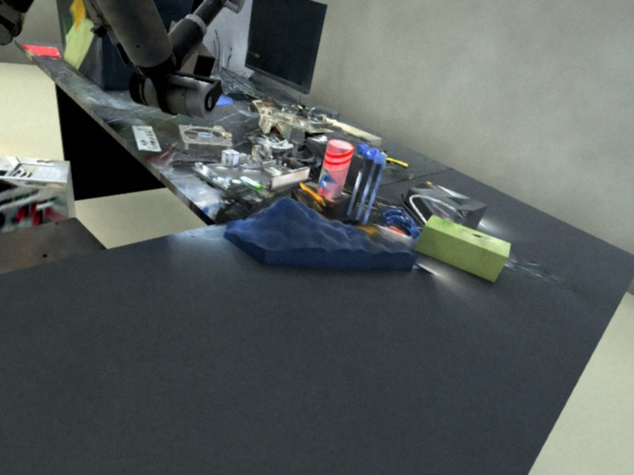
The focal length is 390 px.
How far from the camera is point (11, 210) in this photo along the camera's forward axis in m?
1.319

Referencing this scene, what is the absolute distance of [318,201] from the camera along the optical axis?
796 mm

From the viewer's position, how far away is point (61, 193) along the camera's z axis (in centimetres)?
131.3

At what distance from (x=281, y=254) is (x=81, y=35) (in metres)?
1.135

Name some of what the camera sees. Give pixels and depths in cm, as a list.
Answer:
- black monitor [276,52]: 150.8 cm
- grey computer fan [201,135]: 100.9 cm
- motherboard [248,184]: 85.6 cm
- red striped can [339,151]: 76.8 cm
- dark blue cloth [341,242]: 68.7 cm
- green box [477,260]: 75.6 cm

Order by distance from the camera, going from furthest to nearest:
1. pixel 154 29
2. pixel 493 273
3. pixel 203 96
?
pixel 493 273 > pixel 203 96 > pixel 154 29

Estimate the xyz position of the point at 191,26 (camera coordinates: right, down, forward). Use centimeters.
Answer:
(-24.0, -40.5, 74.6)

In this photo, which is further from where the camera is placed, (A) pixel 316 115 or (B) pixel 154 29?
(A) pixel 316 115

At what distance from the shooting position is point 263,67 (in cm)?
157.8

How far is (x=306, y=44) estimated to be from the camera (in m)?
1.389

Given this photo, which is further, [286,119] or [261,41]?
[261,41]

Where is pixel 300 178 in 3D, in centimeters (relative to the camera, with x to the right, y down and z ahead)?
(-4.0, -14.2, 93.2)

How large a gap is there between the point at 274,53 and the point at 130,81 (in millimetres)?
990

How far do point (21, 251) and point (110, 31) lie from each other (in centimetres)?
62.1

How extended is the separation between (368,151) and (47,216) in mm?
1190

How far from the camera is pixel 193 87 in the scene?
2.080 feet

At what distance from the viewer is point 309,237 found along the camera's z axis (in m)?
0.671

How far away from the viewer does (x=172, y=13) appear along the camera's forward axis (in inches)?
51.67
